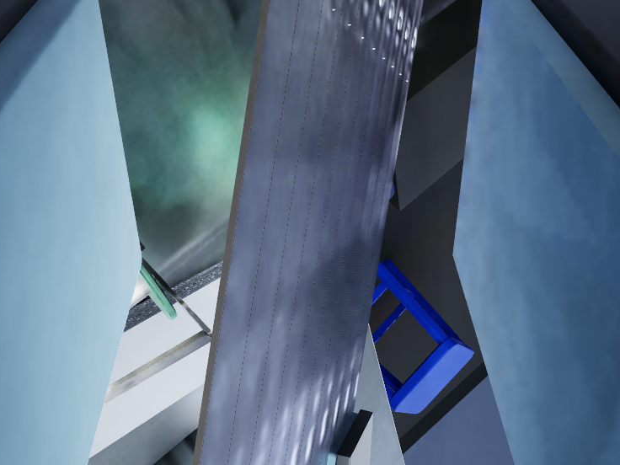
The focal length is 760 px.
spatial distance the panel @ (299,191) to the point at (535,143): 0.097 m.
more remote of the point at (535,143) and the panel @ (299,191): The panel @ (299,191).
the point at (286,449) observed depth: 0.172 m.
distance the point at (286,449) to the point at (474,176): 0.120 m.
